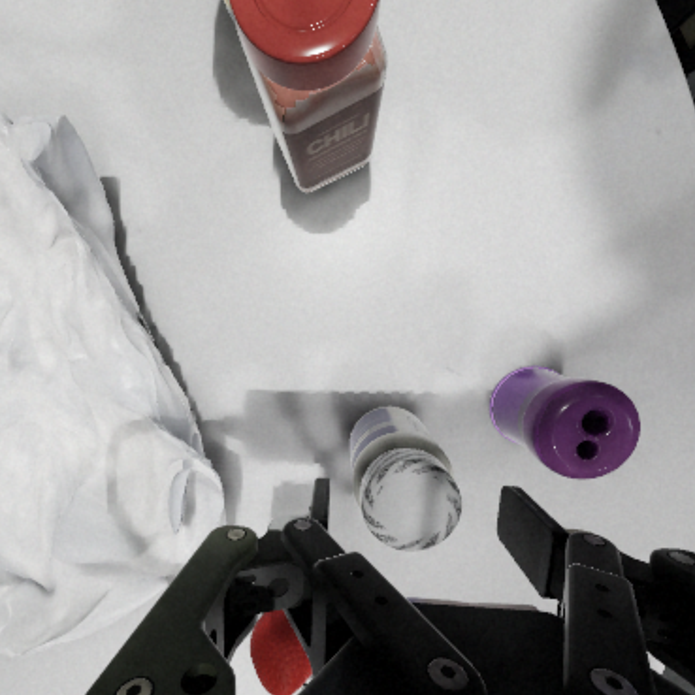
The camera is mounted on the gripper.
Query: By how much does the camera's distance to point (402, 251) exceed its distance to point (590, 473)?
Result: 0.052m.
Query: From the camera, how far is the purple pencil sharpener seen at (503, 420)?
Result: 0.221m.
Query: farther from camera: point (277, 552) than point (635, 424)? Answer yes or no.
Result: No.
Query: I want to know how far point (211, 95) is from the camera.
Result: 0.225m.
Query: What's the distance from my viewpoint to point (688, 238)?
Result: 0.236m.
Query: Estimate how far from the lens point (108, 38) is.
Result: 0.222m.
Query: If you measured straight from point (277, 552) to the purple pencil sharpener seen at (503, 420) with a ruler, what would you get?
Result: 0.157m.
